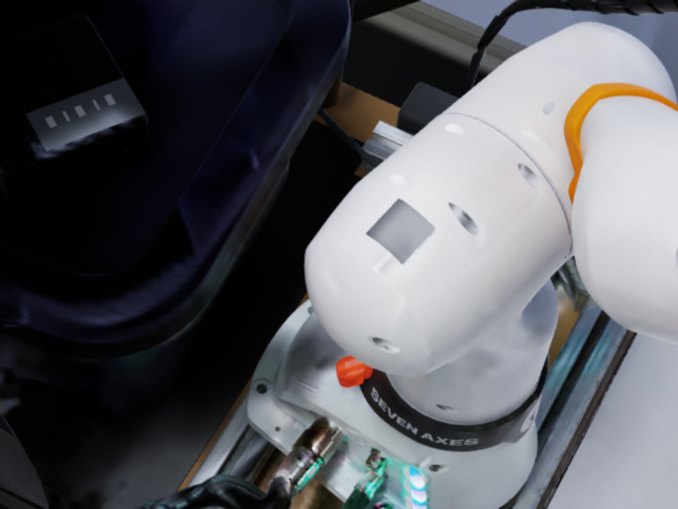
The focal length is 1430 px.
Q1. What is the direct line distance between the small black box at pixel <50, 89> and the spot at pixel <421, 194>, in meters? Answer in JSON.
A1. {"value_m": 0.380}

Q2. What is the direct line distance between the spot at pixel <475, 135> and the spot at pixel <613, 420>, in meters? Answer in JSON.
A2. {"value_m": 0.475}

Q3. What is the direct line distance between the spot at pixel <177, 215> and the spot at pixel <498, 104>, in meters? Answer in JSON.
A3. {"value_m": 0.295}

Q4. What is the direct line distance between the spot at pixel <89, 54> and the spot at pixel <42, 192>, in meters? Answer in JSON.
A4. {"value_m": 0.110}

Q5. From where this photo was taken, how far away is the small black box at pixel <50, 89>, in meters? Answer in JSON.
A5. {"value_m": 1.020}

